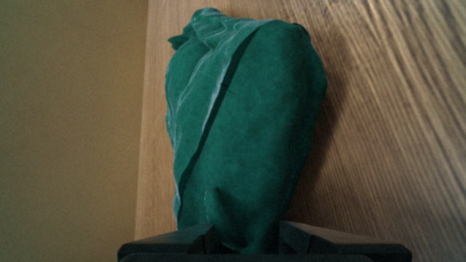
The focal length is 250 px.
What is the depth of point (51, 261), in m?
0.403
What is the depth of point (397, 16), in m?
0.125
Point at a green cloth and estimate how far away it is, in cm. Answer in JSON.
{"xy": [250, 85], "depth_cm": 12.3}
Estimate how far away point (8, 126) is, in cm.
44.4
